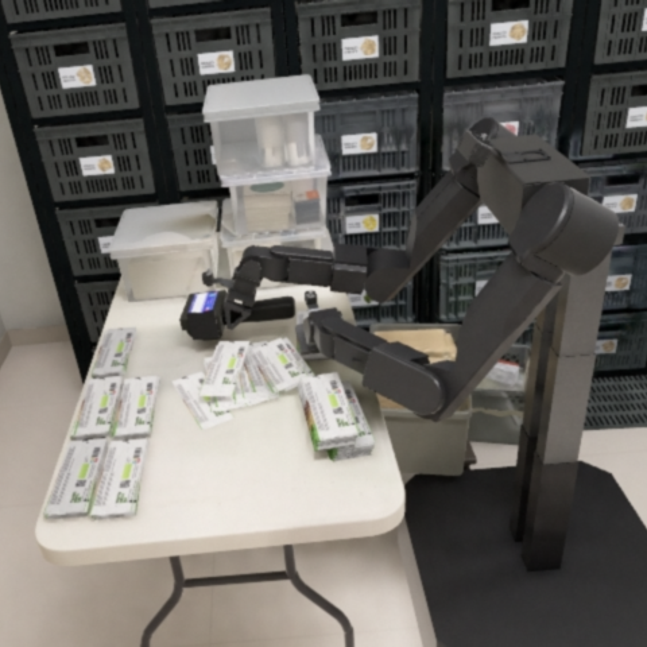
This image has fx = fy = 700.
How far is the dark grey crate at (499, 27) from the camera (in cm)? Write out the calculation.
Physical span ~ 37.1 cm
Edges: (445, 39), (568, 39)
Span in pixels = 568 - 445 = 123 px
Depth = focal length * physical span / span in pixels = 700 * 37.1 / 123 = 211.1 cm
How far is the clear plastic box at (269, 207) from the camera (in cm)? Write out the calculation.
Physical span ~ 25.1 cm
Edges: (233, 211), (325, 201)
Span in pixels = sqrt((325 - 233)**2 + (211 - 201)**2) = 93 px
Depth = focal length * physical span / span in pixels = 700 * 25.1 / 93 = 188.9 cm
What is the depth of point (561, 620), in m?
1.61
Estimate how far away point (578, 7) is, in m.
2.08
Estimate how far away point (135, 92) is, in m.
2.25
